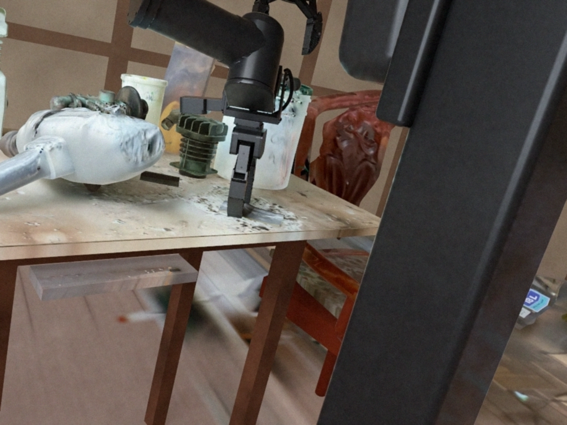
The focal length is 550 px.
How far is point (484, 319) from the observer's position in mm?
647

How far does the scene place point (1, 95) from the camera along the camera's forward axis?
0.976 metres

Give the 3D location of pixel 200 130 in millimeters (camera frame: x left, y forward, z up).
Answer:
(167, 1099, 163)

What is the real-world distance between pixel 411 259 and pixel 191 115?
0.633 meters

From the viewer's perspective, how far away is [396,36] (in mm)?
678

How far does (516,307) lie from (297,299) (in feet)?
2.954

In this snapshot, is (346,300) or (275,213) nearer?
(275,213)

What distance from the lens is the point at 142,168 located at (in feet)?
2.548

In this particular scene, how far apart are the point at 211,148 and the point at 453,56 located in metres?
0.616

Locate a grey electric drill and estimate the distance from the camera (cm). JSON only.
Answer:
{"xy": [117, 140], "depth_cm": 73.7}

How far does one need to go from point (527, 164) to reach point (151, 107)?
2.653 ft

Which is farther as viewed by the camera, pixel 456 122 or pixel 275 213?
pixel 275 213

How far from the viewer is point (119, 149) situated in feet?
2.428

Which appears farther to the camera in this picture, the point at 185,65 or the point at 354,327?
the point at 185,65

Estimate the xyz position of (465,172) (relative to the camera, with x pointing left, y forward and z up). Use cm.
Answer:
(-20.7, 62.3, 4.5)

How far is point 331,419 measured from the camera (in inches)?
30.68

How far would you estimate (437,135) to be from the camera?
25.56 inches

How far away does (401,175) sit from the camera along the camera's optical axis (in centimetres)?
68.7
